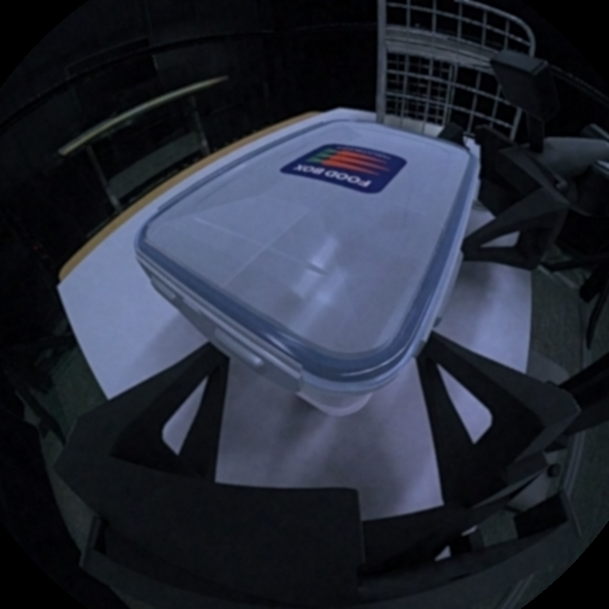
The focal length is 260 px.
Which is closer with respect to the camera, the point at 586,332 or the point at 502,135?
the point at 502,135

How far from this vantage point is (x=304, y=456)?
132 millimetres

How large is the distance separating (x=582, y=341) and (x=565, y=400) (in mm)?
1432

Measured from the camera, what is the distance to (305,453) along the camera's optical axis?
5.24 inches

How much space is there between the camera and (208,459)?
84mm

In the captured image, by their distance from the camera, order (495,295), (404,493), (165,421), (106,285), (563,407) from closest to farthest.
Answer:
1. (563,407)
2. (165,421)
3. (404,493)
4. (495,295)
5. (106,285)

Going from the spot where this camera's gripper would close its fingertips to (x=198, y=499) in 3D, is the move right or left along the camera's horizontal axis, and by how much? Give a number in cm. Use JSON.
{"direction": "left", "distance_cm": 2.7}

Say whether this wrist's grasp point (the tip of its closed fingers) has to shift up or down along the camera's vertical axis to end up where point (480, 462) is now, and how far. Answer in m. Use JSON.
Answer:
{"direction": "down", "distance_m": 0.033}

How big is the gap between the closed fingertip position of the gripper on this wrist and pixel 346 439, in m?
0.068

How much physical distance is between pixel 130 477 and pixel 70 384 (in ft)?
4.323

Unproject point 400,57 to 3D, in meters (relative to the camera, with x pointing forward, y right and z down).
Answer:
(0.867, 0.520, -1.344)

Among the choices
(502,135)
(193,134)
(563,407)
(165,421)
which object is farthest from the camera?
(193,134)

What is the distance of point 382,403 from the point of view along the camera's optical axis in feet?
0.484

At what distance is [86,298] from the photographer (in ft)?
0.727

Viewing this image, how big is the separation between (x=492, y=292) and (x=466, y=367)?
0.170 m

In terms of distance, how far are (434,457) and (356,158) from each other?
174 millimetres

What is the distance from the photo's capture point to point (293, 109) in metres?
1.270

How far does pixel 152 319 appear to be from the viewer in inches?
7.77

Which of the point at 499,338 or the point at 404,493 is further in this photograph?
the point at 499,338

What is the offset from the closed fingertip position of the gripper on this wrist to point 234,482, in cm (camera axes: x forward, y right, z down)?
(0.8, -5.0, 8.9)

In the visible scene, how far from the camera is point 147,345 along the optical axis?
182mm

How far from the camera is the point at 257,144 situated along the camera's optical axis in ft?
1.378

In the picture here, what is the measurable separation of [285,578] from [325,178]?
0.403 ft

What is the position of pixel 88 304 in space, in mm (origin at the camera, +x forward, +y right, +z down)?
(216, -240, 0)

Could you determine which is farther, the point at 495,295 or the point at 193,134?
the point at 193,134

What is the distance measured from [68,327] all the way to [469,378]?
5.104ft

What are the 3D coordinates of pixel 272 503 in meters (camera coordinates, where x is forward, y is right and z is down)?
(0.034, -0.005, 0.033)
